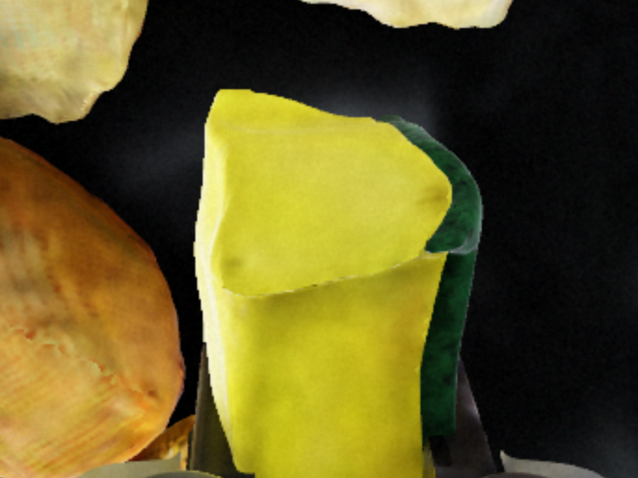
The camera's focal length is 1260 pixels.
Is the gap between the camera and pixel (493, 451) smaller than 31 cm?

Yes.

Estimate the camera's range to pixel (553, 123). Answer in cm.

20.4 cm or so.

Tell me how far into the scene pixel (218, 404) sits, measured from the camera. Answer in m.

About 0.130 m.

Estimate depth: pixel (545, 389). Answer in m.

Roughly 0.228 m from the viewpoint.

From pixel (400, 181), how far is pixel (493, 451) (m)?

My estimate is 0.122 m.

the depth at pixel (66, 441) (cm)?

Looks like 20.1 cm.

